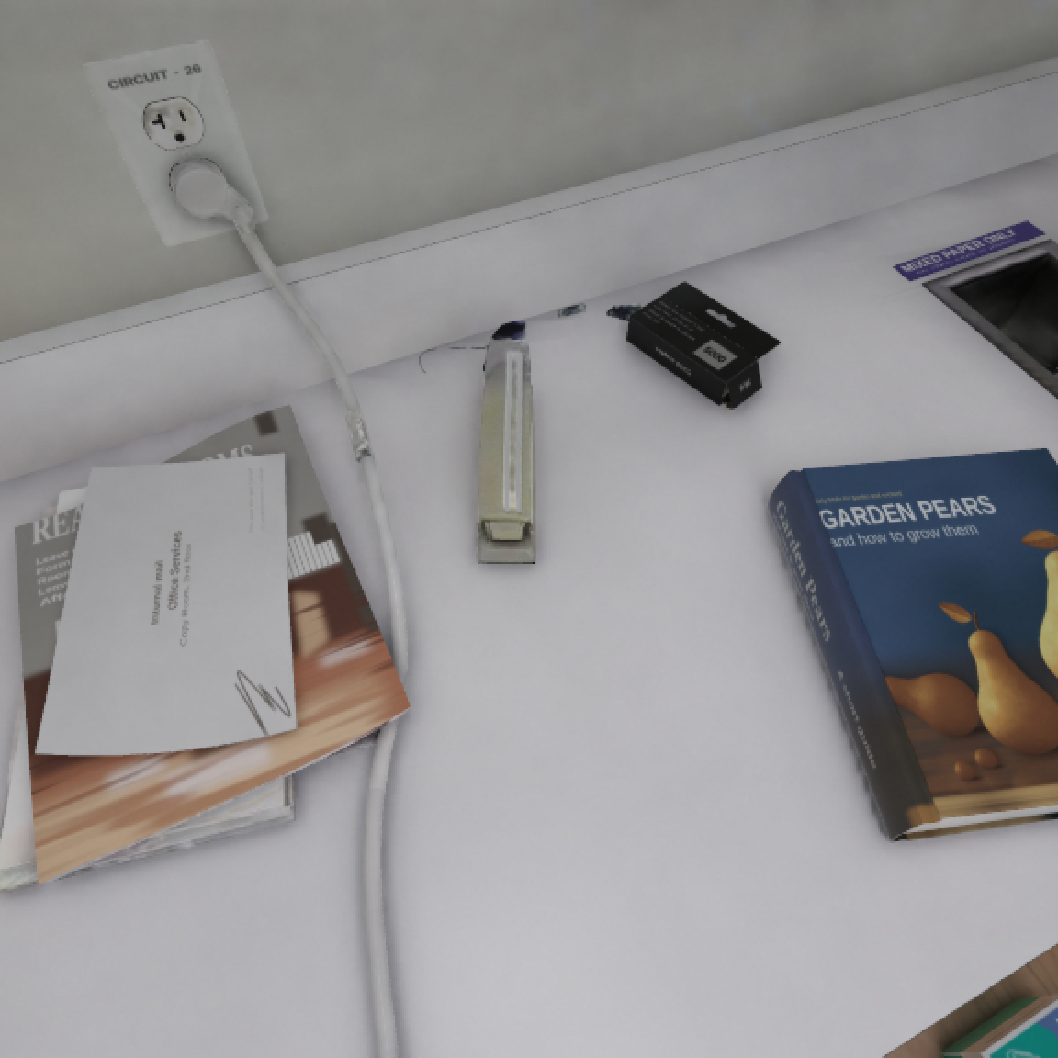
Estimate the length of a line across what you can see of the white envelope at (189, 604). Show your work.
Real span ≈ 14.5 cm
Edge pixels: (62, 610), (288, 600)
Apparent span = √((288 - 62)² + (610 - 600)²) = 226 px
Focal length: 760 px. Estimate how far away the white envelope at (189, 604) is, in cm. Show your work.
Depth = focal length × real span / apparent span = 760 × 14.5 / 226 = 48.8 cm
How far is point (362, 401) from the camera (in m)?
0.63
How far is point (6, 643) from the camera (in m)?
0.51
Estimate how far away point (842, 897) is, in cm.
41.6
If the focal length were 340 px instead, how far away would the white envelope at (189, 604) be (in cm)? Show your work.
Depth = focal length × real span / apparent span = 340 × 14.5 / 226 = 21.8 cm
